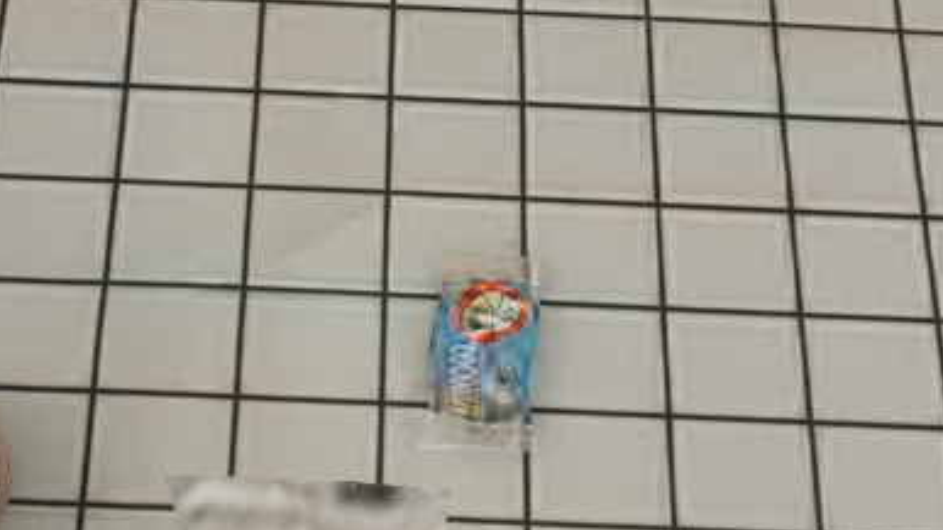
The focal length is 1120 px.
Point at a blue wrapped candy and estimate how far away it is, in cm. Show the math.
Position in the image: (494, 355)
Edge pixels: (477, 449), (487, 254)
Apparent span = sqrt((487 - 477)^2 + (449 - 254)^2) = 195 px
Physical span: about 6.9 cm
Distance from the camera = focal length * physical span / apparent span = 1120 * 6.9 / 195 = 39.6 cm
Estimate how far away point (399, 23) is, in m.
0.41
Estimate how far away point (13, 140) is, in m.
0.39
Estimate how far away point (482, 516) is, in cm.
35.8
